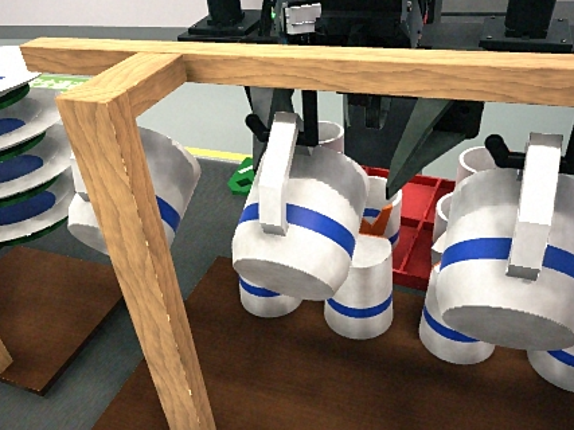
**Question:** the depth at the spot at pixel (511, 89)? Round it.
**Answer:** approx. 16 cm

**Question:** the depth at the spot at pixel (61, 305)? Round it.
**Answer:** approx. 42 cm

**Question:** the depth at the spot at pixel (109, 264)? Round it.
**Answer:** approx. 48 cm

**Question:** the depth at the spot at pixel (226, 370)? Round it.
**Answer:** approx. 35 cm

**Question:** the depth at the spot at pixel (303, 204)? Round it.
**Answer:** approx. 22 cm

